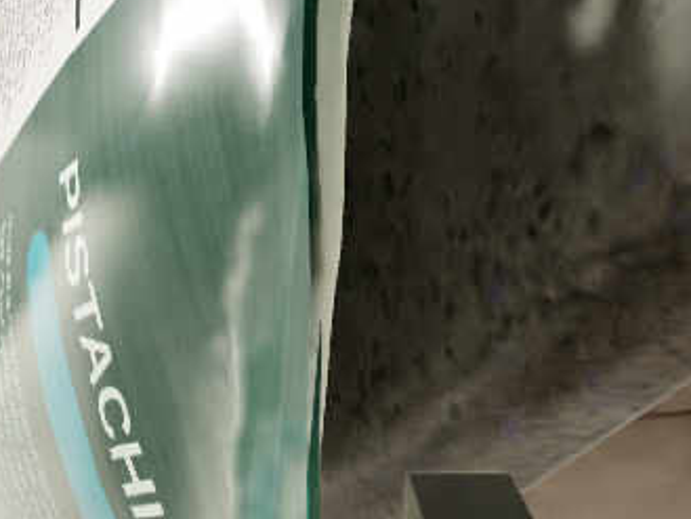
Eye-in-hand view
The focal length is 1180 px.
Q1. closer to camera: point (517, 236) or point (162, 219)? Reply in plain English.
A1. Point (162, 219), I think.

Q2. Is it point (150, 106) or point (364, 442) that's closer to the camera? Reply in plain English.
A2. The nearer one is point (150, 106).

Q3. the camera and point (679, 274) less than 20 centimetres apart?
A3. Yes.

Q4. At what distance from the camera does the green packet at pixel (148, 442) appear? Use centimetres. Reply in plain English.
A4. Roughly 12.5 centimetres from the viewpoint.

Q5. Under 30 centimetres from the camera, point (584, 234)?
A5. Yes.

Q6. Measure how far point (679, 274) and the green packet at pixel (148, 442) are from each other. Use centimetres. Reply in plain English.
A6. About 5.9 centimetres.

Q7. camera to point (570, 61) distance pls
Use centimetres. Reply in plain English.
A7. Around 13.1 centimetres.

